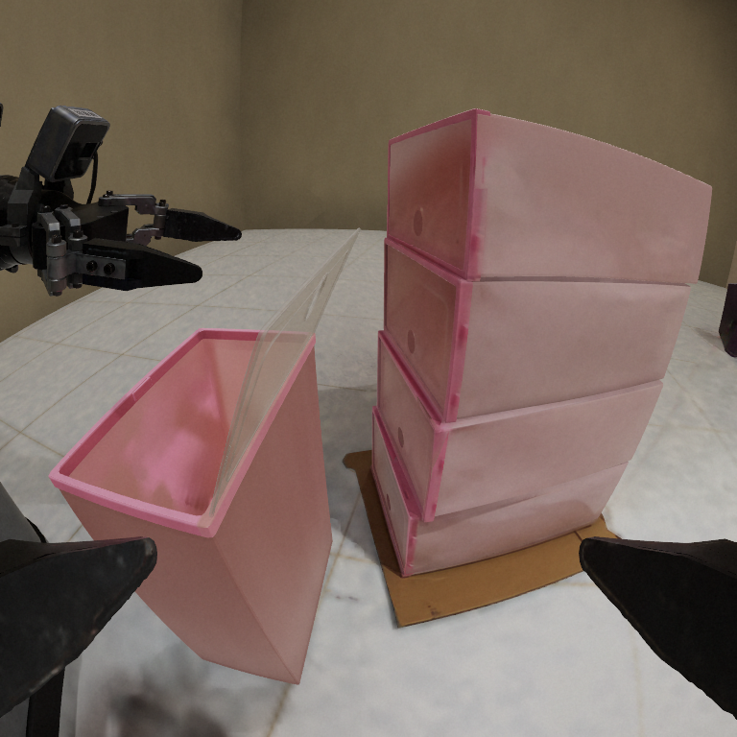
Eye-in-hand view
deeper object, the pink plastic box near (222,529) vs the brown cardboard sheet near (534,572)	The brown cardboard sheet.
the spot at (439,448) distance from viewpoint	30 cm.
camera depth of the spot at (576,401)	31 cm.
